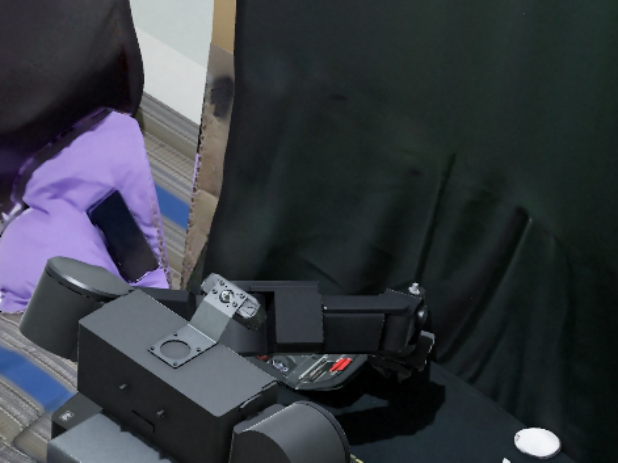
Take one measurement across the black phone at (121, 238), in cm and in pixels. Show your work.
Physical size ≈ 6.3 cm
Edge pixels: (109, 246), (140, 228)
Size in pixels = √((140 - 109)² + (246 - 228)²) = 36 px
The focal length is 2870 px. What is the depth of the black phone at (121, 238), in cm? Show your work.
Distance from the camera = focal length × physical size / size in pixels = 2870 × 6.3 / 36 = 502.2 cm
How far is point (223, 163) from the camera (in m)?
4.64
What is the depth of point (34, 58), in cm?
516.9
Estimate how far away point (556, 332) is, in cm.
433.8
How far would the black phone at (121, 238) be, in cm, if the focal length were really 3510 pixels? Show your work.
Distance from the camera = focal length × physical size / size in pixels = 3510 × 6.3 / 36 = 614.2 cm
